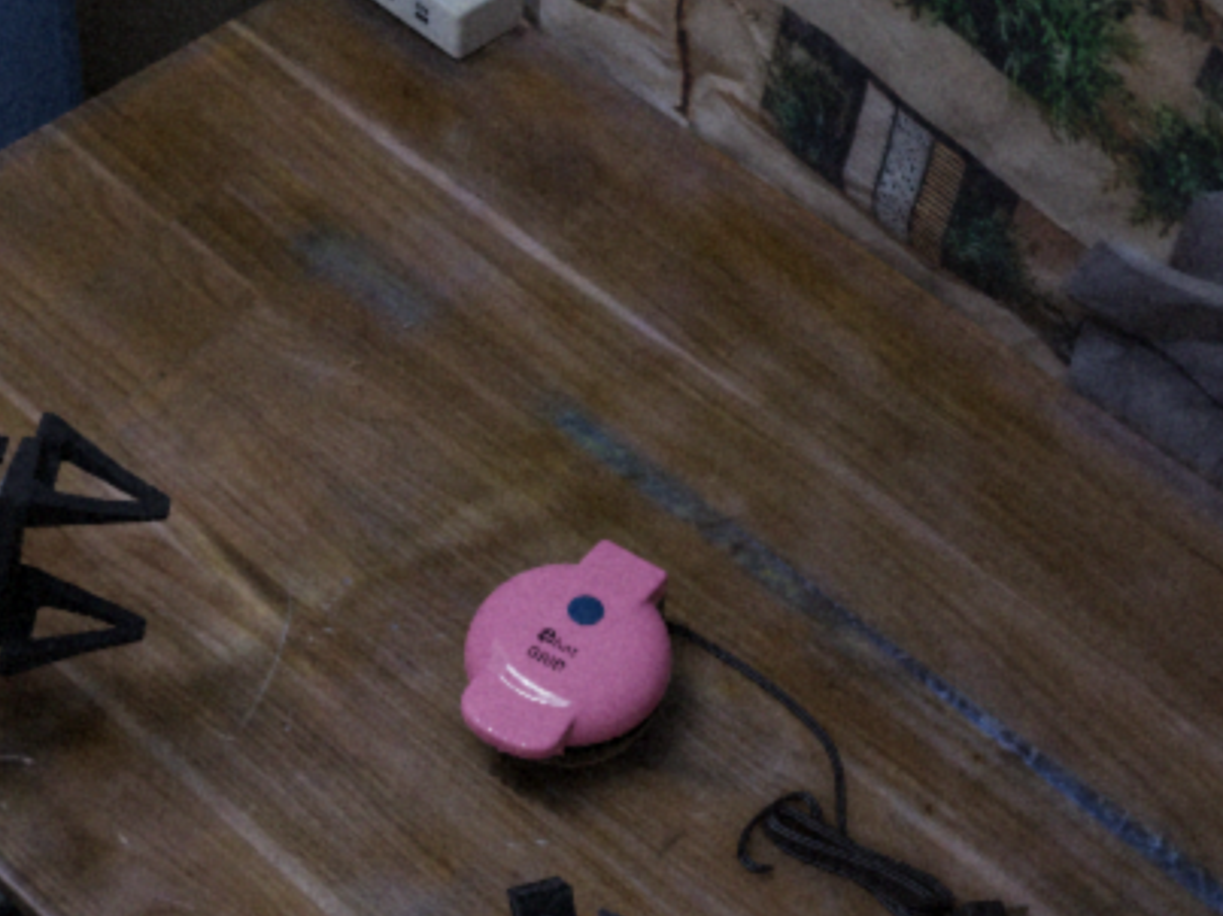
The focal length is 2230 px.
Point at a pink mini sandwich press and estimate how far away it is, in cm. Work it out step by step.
Location: (544, 644)
Endpoints: (464, 653), (669, 653)
Size in the image = 669 - 464 = 205 px
True size ≈ 12.0 cm
Distance = focal length · true size / size in the image = 2230 · 12.0 / 205 = 130.5 cm
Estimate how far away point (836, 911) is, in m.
1.29
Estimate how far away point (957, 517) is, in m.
1.47
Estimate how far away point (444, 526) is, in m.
1.43
